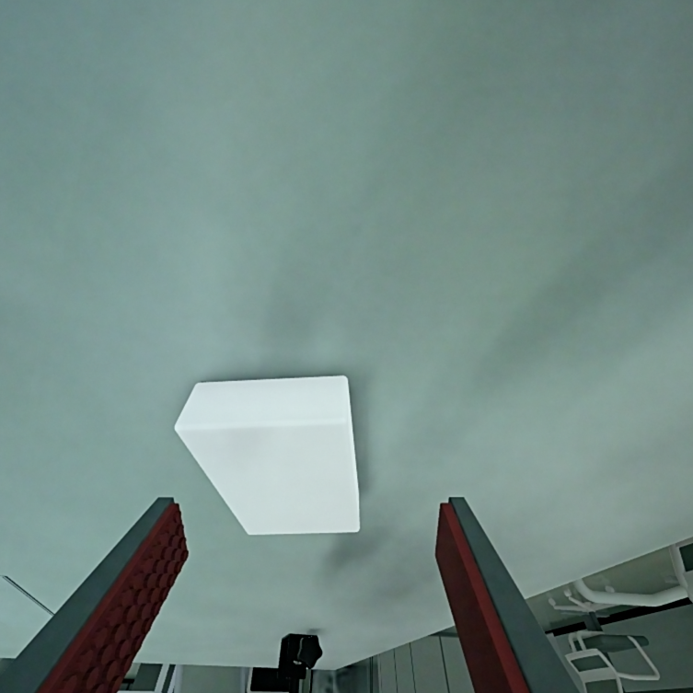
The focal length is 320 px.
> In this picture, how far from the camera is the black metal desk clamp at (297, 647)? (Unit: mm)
Its depth is about 505 millimetres.
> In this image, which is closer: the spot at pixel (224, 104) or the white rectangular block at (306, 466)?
The spot at pixel (224, 104), I think.
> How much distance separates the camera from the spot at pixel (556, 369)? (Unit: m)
Roughly 0.132 metres.
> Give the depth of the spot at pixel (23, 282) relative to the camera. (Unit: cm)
About 10.7 centimetres.
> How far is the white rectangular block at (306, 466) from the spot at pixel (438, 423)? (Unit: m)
Somewhere around 0.067 metres.
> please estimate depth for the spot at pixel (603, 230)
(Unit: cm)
Close to 9.5 centimetres.
